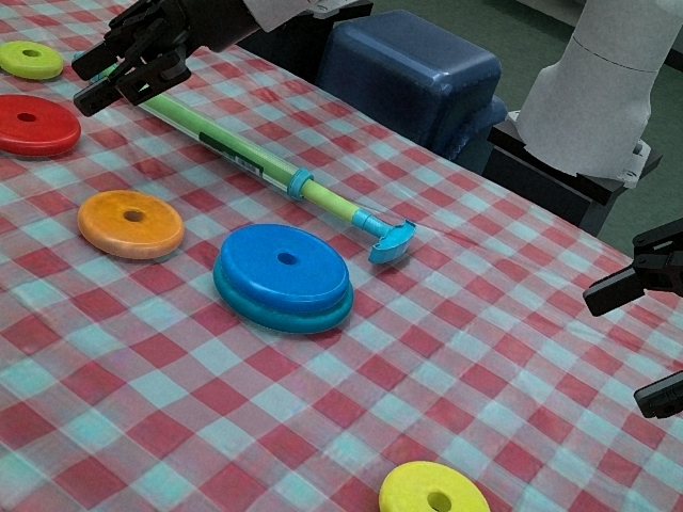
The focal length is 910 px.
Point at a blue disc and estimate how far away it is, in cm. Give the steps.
Location: (296, 266)
Edge pixels: (221, 247), (347, 289)
Span in the image = √((347 - 221)² + (289 - 247)²) = 133 px
Real span ≈ 10.7 cm
Distance = focal length · real span / span in the image = 910 · 10.7 / 133 = 73.2 cm
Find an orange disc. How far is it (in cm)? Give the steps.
Location: (112, 229)
Edge pixels: (78, 214), (183, 235)
Span in the image = √((183 - 78)² + (235 - 214)²) = 107 px
Real span ≈ 8.6 cm
Distance = focal length · real span / span in the image = 910 · 8.6 / 107 = 73.1 cm
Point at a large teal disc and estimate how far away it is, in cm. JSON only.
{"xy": [322, 317], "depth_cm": 71.7}
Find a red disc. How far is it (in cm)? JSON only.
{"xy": [22, 120], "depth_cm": 84.8}
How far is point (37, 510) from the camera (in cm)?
51.3
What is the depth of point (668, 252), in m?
0.622
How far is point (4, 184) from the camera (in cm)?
77.1
